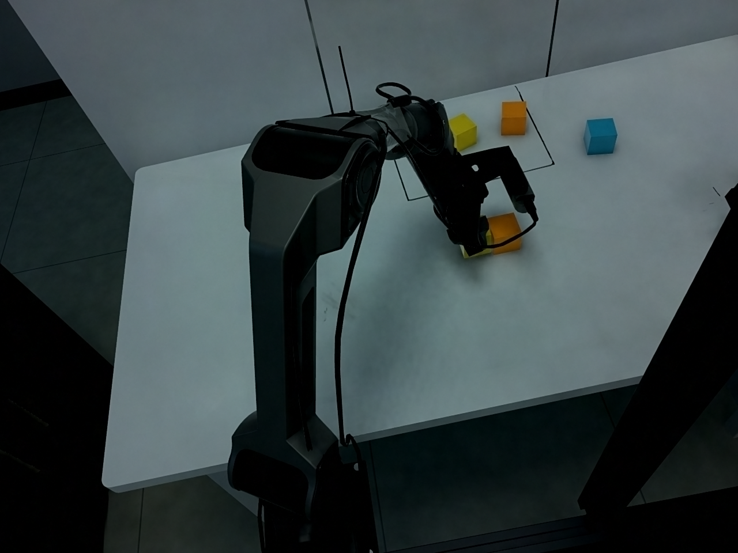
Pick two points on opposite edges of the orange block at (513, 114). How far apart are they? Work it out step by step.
Real size ≈ 5.6 cm
Edges: (513, 101), (513, 135)
Apparent size = 135 − 101 = 34 px
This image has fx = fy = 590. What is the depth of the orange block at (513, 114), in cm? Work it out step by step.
Depth = focal length × real size / apparent size = 590 × 5.6 / 34 = 97.2 cm
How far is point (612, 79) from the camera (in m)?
1.06
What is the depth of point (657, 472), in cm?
137.4
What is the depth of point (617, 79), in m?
1.06
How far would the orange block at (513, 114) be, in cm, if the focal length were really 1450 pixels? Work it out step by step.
Depth = focal length × real size / apparent size = 1450 × 5.6 / 34 = 238.8 cm
